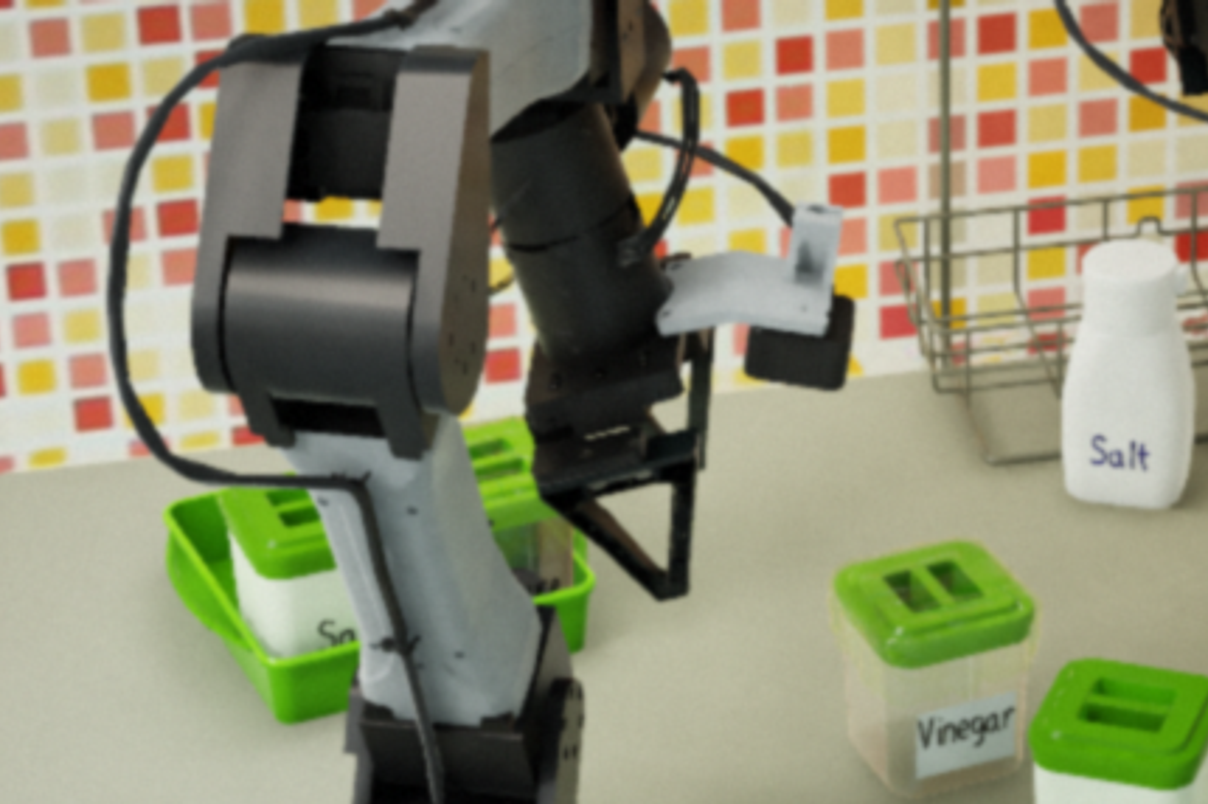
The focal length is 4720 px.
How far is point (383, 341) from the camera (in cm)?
161.5
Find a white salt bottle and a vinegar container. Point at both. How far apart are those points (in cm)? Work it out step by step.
White salt bottle: at (1141, 428), depth: about 220.0 cm
Vinegar container: at (917, 614), depth: about 198.3 cm
Offset across the image: about 14.5 cm
Depth offset = 220.0 - 198.3 = 21.7 cm
Straight-line distance = sqrt(offset across the image^2 + depth offset^2) = sqrt(14.5^2 + 21.7^2) = 26.1 cm
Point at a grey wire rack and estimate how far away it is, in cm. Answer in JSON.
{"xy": [945, 338], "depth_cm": 233.4}
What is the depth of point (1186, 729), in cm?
190.2
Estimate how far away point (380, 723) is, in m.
1.83
